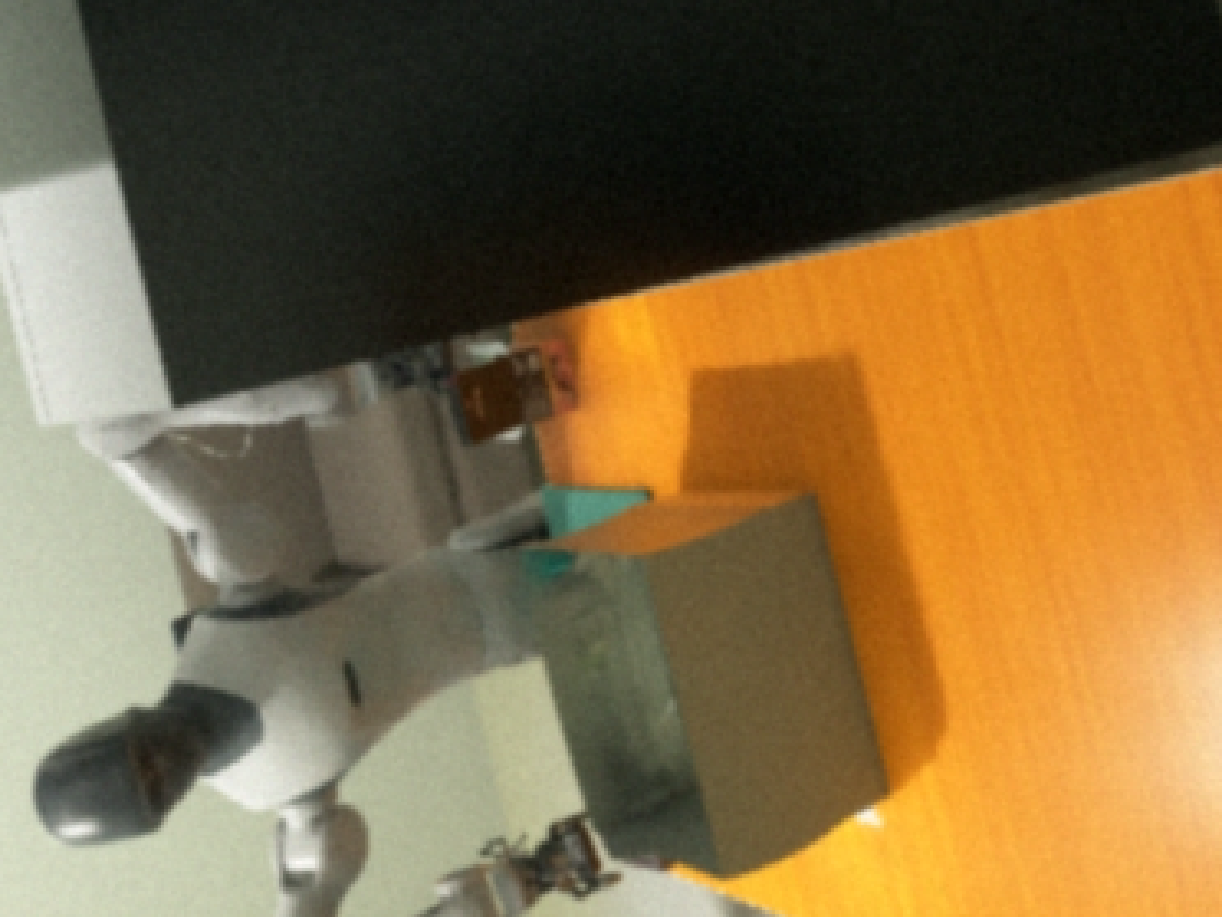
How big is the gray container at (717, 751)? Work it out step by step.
True size ≈ 48.1 cm
Edges: (660, 498), (753, 870)
Size in the image = √((753 − 660)² + (870 − 498)²) = 383 px
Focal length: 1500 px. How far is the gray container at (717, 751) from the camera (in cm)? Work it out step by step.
Distance = focal length × true size ÷ size in the image = 1500 × 48.1 ÷ 383 = 188.4 cm
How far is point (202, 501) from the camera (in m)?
2.268
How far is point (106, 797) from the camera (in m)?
2.029
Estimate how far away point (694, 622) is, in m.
1.783
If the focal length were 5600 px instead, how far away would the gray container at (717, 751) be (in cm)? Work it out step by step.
Distance = focal length × true size ÷ size in the image = 5600 × 48.1 ÷ 383 = 703.3 cm
